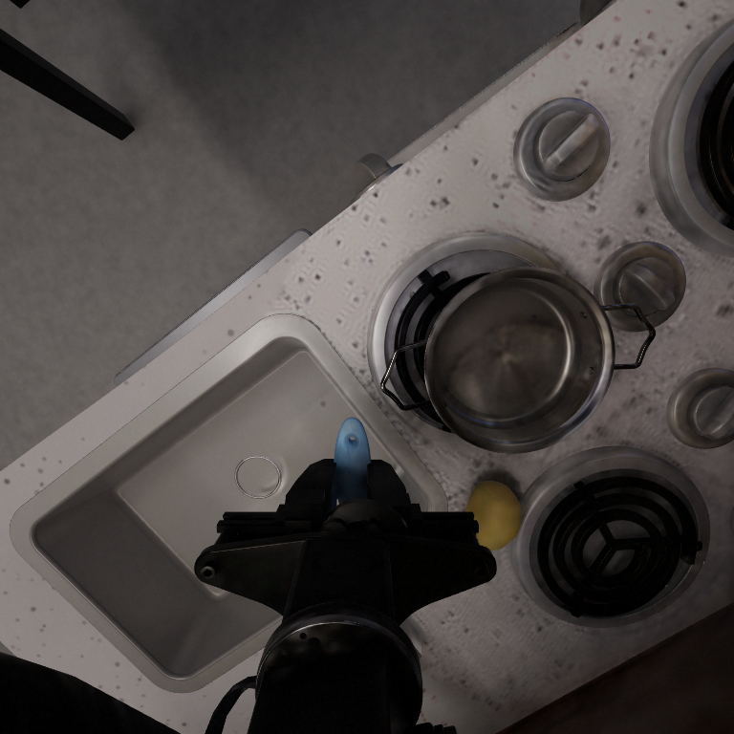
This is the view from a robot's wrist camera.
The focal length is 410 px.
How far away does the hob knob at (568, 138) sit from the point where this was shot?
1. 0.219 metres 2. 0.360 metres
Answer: 1
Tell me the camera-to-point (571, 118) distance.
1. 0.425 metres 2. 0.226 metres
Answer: 2
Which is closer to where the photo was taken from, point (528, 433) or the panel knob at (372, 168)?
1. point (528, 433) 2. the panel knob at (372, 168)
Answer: 1
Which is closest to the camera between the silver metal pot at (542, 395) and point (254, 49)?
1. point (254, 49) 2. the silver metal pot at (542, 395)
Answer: 2
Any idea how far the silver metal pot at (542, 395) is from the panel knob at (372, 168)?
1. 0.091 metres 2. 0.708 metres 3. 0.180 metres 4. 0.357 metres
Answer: 3
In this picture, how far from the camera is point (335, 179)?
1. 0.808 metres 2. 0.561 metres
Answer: 1
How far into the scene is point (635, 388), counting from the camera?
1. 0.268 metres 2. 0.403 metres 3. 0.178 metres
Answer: 1
